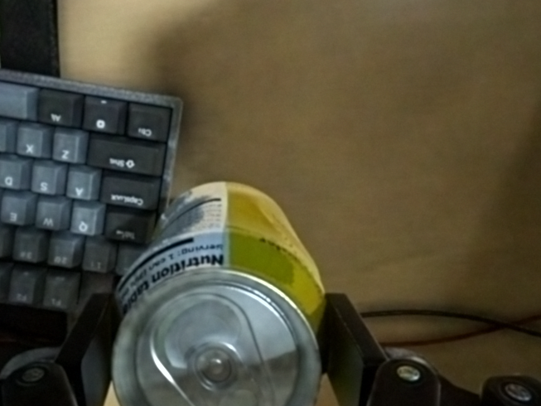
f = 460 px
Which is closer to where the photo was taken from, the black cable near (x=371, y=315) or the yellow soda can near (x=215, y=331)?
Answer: The yellow soda can sits closer.
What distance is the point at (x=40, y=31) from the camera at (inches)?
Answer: Roughly 9.6 in.
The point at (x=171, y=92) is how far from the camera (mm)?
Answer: Depth: 265 mm.
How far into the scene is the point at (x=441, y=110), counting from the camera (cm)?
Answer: The point at (x=441, y=110) sits about 28.8 cm away.
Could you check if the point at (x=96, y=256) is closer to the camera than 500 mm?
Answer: yes
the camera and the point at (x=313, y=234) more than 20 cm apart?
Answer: yes
